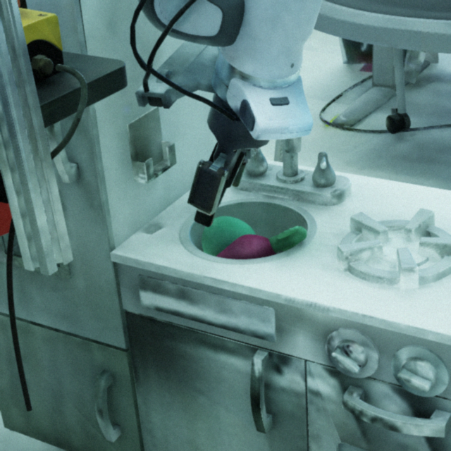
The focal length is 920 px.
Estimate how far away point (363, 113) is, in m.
2.565
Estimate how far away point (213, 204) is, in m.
1.004
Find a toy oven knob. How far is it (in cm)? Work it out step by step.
Position in the image: (351, 350)
Endpoints: (335, 345), (365, 365)
Span in the image = sqrt((365 - 335)^2 + (365 - 345)^2) = 36 px
True span: about 3.7 cm
Distance from the camera = focal length * true span / span in the image = 920 * 3.7 / 36 = 94.6 cm
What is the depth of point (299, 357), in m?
1.006
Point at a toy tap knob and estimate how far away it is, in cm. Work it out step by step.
Position in the image: (321, 175)
Endpoints: (324, 151), (324, 187)
Span in the image = 187 - 151 = 36 px
True span: about 4.4 cm
Distance from the camera = focal length * true span / span in the image = 920 * 4.4 / 36 = 112.4 cm
